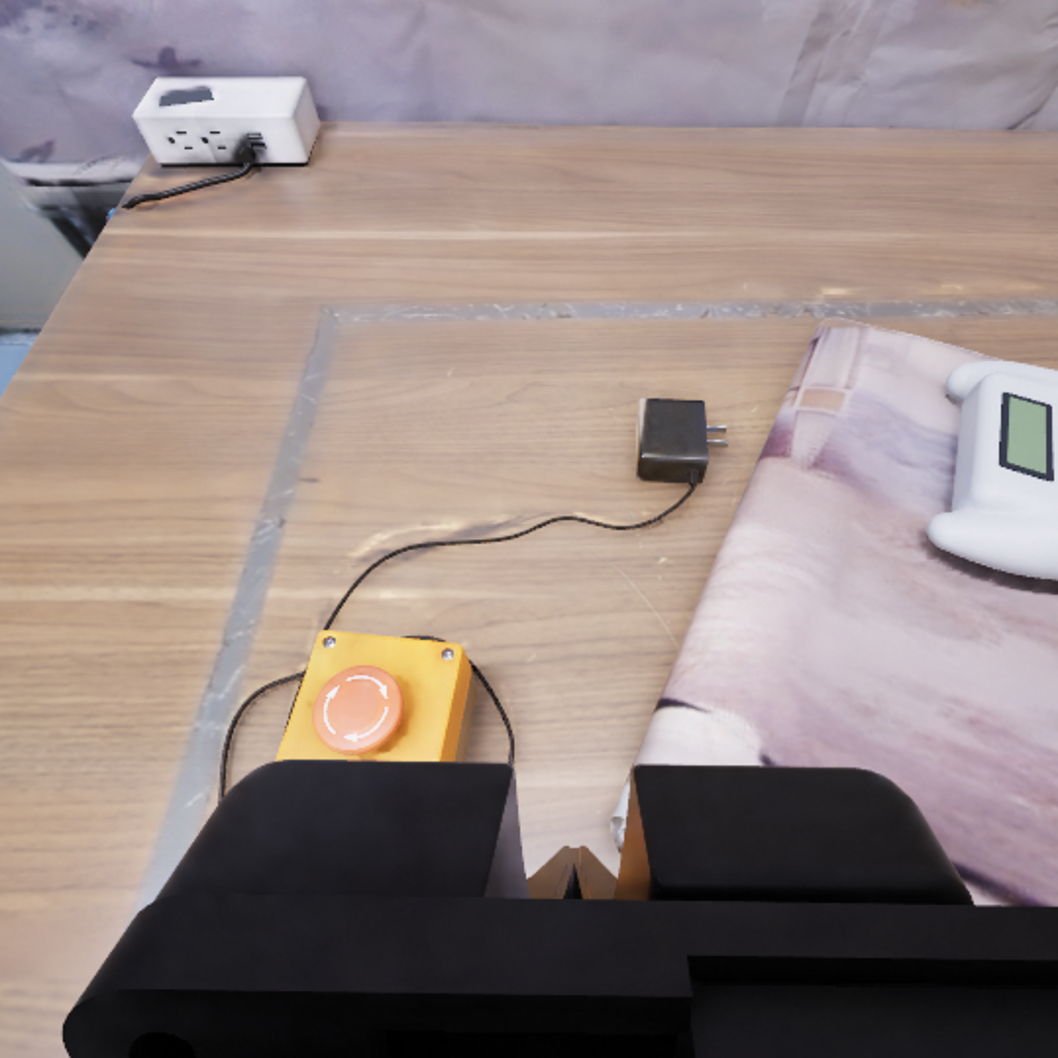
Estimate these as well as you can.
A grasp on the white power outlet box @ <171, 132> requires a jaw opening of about 8.0 cm.
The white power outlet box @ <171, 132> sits 57.7 cm from the camera.
